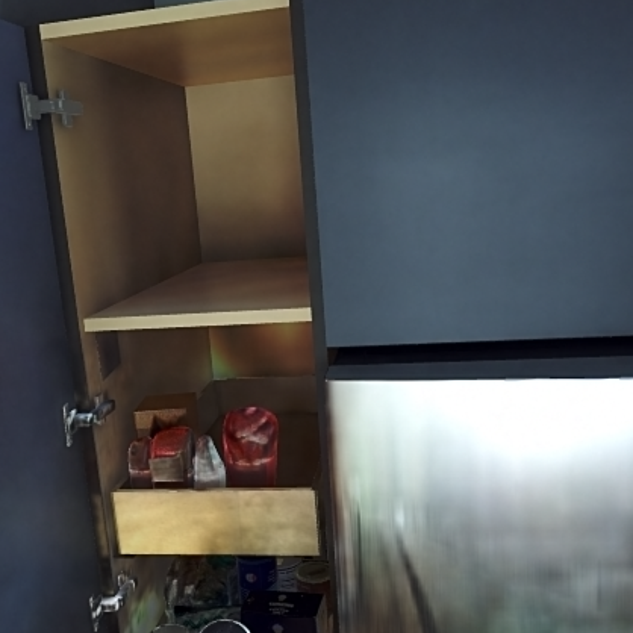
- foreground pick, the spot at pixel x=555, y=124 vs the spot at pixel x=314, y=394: spot at pixel x=555, y=124
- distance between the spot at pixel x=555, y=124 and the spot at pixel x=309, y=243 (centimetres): 33.7
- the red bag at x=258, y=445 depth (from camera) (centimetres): 122.5
